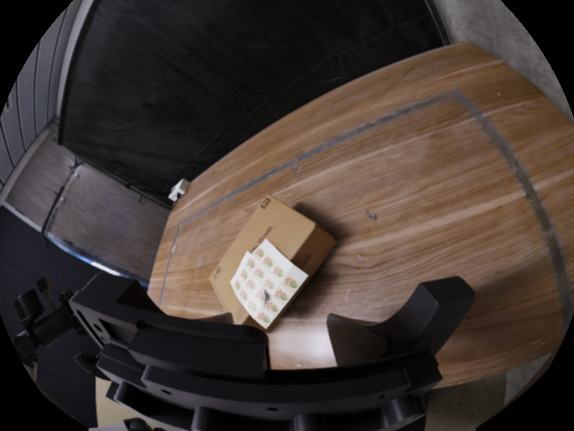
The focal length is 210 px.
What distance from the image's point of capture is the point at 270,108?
0.675 m

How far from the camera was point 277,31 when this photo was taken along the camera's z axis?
0.431 metres

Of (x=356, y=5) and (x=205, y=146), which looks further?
(x=205, y=146)

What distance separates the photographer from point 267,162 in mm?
588

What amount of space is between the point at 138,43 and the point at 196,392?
0.840 meters

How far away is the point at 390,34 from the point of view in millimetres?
400

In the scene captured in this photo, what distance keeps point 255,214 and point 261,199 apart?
0.142 m

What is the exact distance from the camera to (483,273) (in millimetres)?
170

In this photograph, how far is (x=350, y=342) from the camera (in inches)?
3.77

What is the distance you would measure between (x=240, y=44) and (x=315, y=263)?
24.49 inches

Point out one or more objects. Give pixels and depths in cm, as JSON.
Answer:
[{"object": "small white box", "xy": [181, 187], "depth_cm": 94.4}]

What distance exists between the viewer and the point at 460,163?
0.802 feet

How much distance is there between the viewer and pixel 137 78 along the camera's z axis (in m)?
0.508

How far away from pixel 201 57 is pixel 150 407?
73.6cm

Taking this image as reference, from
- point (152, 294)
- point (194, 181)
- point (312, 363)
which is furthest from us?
point (194, 181)

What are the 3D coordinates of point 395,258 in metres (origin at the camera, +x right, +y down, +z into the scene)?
(0.152, 0.060, 0.260)

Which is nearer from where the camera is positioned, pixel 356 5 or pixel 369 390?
pixel 369 390

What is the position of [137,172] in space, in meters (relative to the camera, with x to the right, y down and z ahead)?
(-0.823, -0.237, 0.933)
